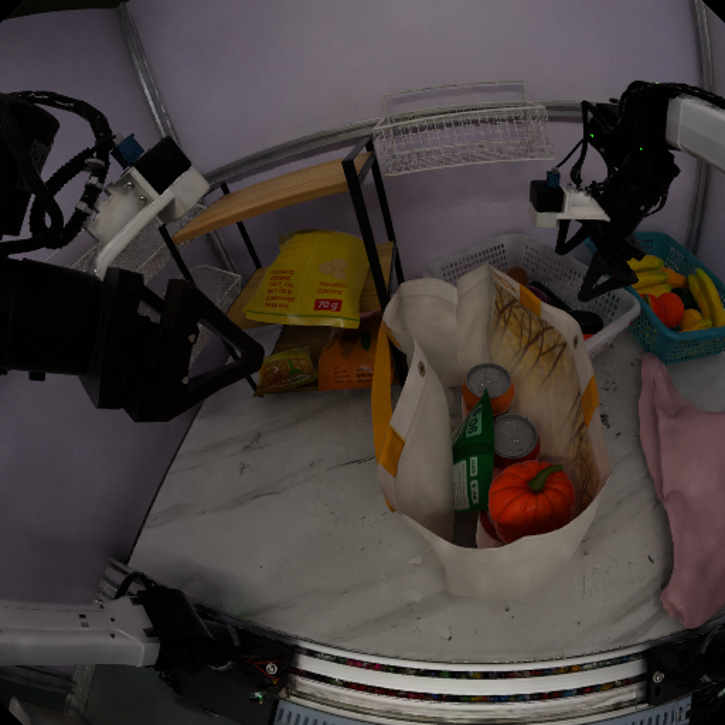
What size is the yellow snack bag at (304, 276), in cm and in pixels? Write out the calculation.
Physical span ≈ 14.6 cm
Endpoints: (264, 274), (365, 281)
Apparent span = √((365 − 264)² + (281 − 274)²) = 101 px
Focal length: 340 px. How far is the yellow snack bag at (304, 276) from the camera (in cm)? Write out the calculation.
Depth = focal length × physical span ÷ apparent span = 340 × 14.6 ÷ 101 = 49.1 cm
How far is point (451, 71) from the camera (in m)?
0.441
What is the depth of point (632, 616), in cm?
22.3
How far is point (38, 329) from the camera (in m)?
0.105
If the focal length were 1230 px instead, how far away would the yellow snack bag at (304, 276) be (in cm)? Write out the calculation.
Depth = focal length × physical span ÷ apparent span = 1230 × 14.6 ÷ 101 = 177.8 cm
